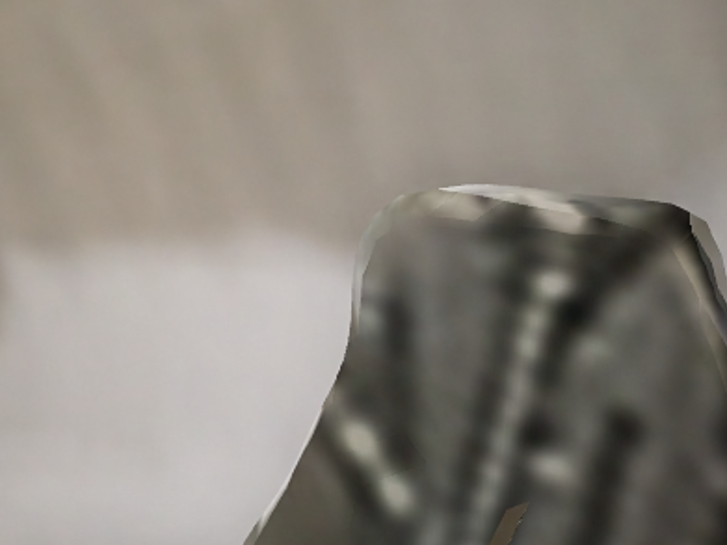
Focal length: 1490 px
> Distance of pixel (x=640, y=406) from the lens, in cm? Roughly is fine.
Along the camera's viewing axis, pixel (x=640, y=406) is 7 cm out.
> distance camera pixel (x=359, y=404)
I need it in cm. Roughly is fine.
From the viewpoint of this photo, pixel (x=359, y=404) is 8 cm away.
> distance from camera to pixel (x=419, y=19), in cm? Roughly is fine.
In camera coordinates, pixel (x=419, y=19) has a depth of 11 cm.
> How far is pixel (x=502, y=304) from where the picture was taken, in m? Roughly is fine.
Measured from the camera, pixel (x=502, y=304) is 0.07 m away.
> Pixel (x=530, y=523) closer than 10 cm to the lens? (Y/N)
Y
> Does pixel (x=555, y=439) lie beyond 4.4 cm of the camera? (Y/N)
Y
